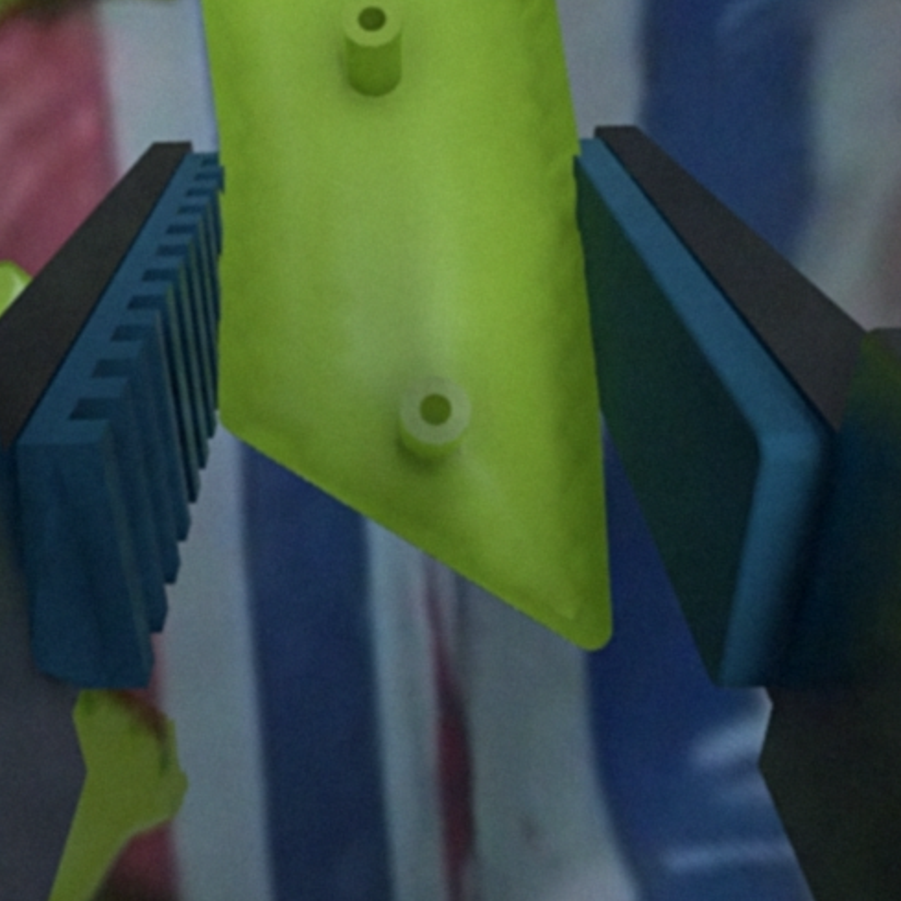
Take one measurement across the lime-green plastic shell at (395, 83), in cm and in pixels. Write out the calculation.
Real span ≈ 3.1 cm
Edge pixels: (216, 106), (565, 63)
Span in the image = √((565 − 216)² + (106 − 63)²) = 352 px
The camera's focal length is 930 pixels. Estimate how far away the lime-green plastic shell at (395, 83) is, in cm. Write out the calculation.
Distance = focal length × real span / span in the image = 930 × 3.1 / 352 = 8.2 cm
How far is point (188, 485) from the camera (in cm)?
6.4
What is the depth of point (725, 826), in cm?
38.9
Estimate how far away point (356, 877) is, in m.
0.513
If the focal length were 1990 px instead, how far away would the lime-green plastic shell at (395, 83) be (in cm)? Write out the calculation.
Distance = focal length × real span / span in the image = 1990 × 3.1 / 352 = 17.5 cm
